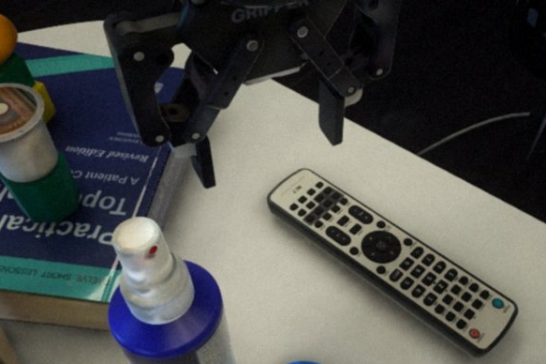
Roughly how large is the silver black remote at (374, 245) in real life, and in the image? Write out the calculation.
Physical size ≈ 20.5 cm
Edges: (282, 179), (503, 336)
Size in the image = sqrt((503 - 282)^2 + (336 - 179)^2) = 271 px
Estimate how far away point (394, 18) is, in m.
0.285
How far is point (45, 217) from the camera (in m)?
0.379
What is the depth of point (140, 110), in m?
0.253
